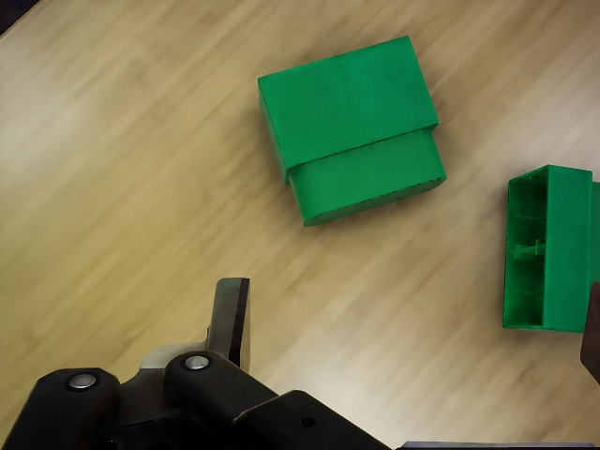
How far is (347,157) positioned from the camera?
10.05 inches

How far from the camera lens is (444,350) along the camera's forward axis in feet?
0.90

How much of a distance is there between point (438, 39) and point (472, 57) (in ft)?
0.06

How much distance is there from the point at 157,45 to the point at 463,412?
0.20 meters

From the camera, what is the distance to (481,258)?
11.09 inches

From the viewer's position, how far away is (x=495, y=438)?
0.27 meters

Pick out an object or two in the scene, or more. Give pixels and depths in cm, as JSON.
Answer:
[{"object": "large green toy brick", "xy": [338, 106], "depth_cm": 25.7}]

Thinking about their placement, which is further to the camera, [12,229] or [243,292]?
[12,229]

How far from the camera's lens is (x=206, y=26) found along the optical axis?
11.54 inches

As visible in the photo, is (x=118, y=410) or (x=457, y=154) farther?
(x=457, y=154)

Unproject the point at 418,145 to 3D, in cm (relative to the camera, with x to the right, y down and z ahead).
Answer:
(4.6, -3.1, 25.7)

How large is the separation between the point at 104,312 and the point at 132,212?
0.04 metres

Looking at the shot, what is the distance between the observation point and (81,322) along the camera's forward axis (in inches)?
10.67

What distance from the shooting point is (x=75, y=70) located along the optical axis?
0.944 feet

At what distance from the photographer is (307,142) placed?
0.25 meters

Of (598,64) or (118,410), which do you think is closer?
(118,410)

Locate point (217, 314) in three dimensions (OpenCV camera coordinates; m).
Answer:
(-0.017, 0.019, 0.139)
